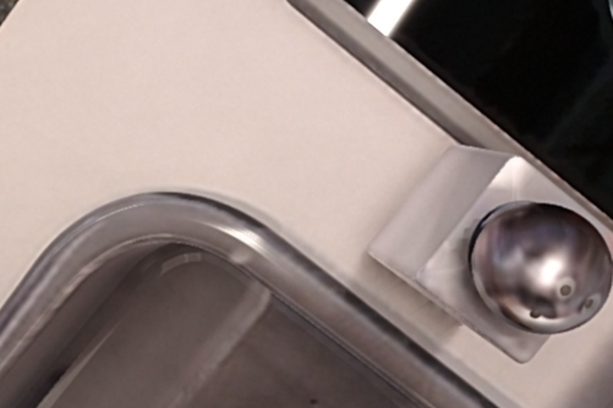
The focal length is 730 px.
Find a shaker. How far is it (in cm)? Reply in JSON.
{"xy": [502, 286], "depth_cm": 12.5}
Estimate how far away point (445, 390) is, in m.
0.207
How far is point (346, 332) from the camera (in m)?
0.205
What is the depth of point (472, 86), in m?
0.199
